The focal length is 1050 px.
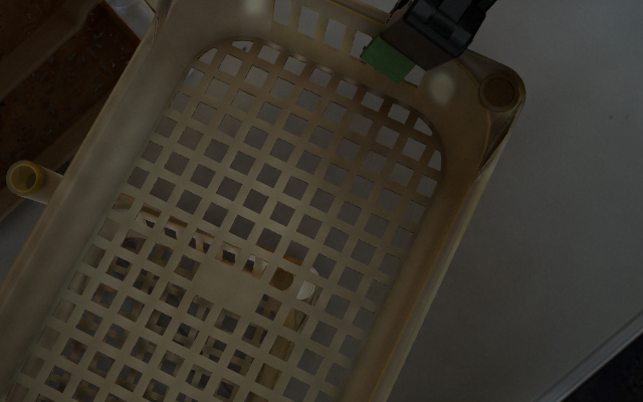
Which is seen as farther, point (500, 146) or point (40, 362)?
point (40, 362)

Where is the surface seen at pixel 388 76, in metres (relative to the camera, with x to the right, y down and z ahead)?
(0.032, -0.059, 0.503)

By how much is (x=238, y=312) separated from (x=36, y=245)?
96 mm

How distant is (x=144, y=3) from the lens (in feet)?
2.06

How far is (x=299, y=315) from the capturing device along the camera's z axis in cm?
69.3

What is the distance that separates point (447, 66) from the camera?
489mm

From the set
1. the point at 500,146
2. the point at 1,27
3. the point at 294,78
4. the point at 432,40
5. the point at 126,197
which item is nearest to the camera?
the point at 432,40

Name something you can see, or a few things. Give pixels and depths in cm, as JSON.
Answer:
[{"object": "cream tray", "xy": [462, 132], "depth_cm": 49.7}]

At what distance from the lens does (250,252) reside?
19.61 inches

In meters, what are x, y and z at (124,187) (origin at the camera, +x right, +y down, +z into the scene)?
(-0.095, -0.007, 0.506)

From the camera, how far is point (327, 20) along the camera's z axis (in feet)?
1.64

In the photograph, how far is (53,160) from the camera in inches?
28.14

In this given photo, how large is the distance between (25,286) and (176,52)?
134 mm

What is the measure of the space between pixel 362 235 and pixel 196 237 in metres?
0.23

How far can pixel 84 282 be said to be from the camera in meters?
0.74

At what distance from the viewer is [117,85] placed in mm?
495

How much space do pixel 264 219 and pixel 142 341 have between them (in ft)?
0.87

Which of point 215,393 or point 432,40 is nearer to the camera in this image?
point 432,40
